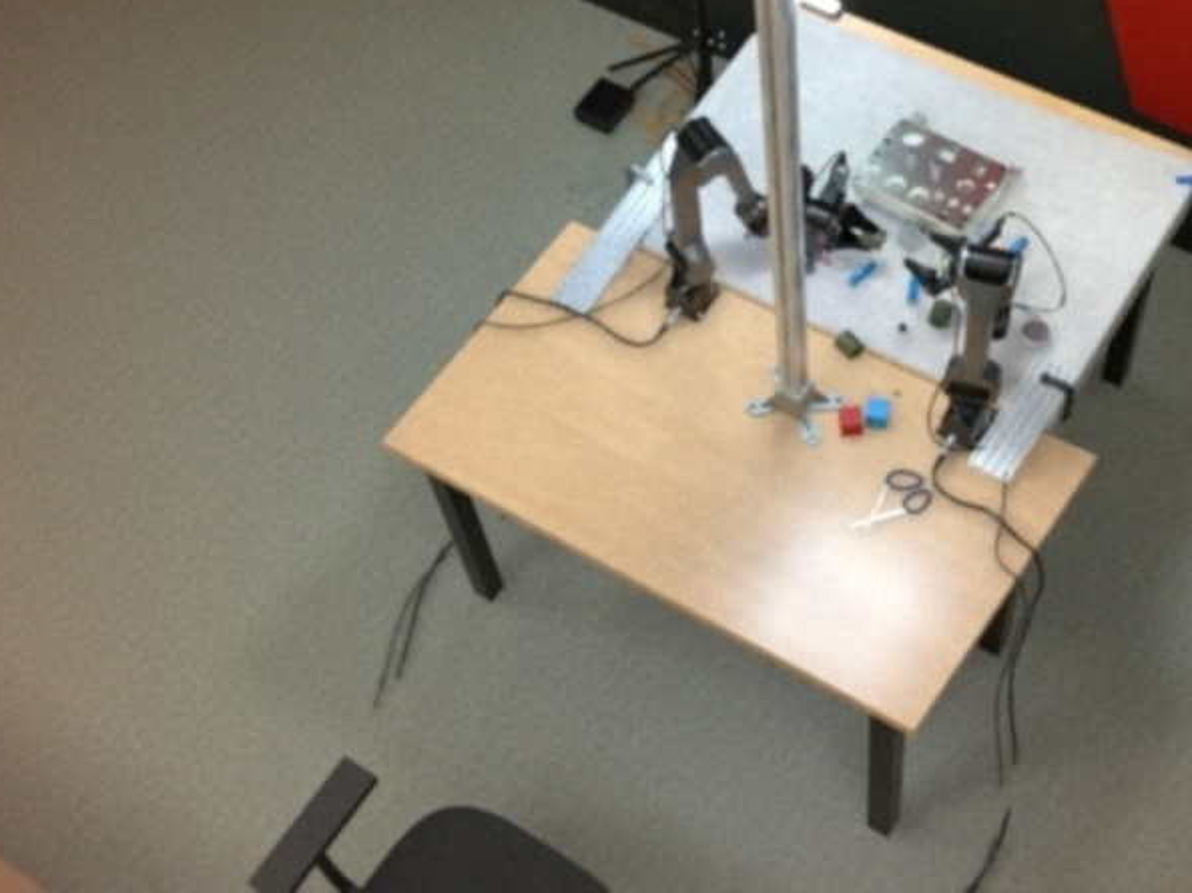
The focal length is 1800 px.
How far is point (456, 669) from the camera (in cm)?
389.6
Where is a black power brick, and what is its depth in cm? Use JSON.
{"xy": [607, 109], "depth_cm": 461.8}
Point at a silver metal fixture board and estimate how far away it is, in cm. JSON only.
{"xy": [896, 169], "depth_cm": 347.3}
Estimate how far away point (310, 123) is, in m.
4.760
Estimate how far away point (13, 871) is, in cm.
298.3
